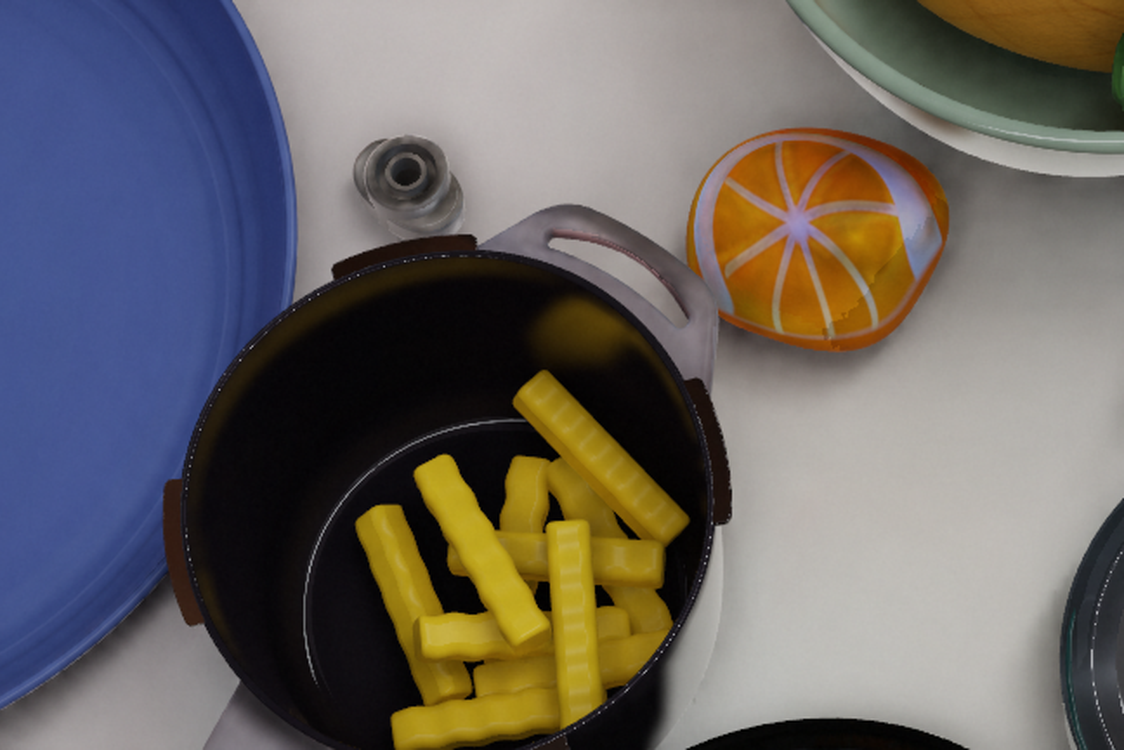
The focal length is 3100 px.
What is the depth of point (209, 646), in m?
0.73
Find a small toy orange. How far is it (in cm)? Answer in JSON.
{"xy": [857, 259], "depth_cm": 70.1}
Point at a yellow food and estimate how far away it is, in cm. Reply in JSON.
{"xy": [588, 686], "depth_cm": 68.5}
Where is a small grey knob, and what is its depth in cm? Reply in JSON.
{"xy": [385, 186], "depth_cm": 74.6}
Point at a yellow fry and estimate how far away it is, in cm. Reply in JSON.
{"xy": [507, 672], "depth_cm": 70.1}
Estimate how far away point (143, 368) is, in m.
0.75
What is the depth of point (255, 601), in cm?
70.3
